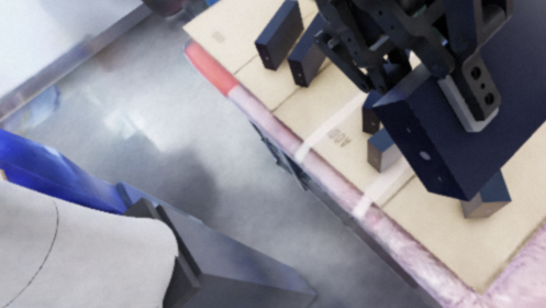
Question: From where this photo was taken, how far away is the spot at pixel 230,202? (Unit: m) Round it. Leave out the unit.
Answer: 1.36

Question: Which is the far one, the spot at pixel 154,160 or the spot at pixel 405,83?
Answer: spot at pixel 154,160

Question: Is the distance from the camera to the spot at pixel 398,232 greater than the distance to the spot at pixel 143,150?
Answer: no

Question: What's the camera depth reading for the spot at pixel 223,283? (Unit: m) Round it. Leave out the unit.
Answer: 0.40

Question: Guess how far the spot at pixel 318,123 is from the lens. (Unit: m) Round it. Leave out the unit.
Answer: 0.56

